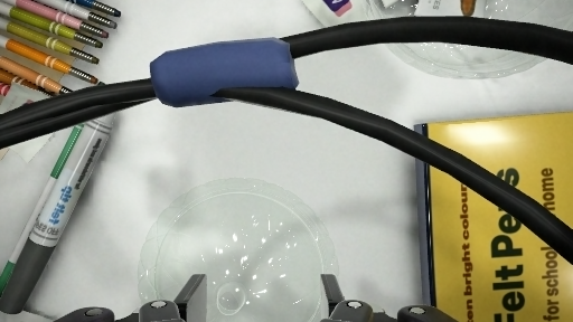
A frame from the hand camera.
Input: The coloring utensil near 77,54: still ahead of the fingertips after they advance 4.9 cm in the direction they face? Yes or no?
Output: Yes
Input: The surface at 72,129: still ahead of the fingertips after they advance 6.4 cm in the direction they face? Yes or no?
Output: Yes
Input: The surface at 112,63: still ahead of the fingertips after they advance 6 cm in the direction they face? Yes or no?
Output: Yes
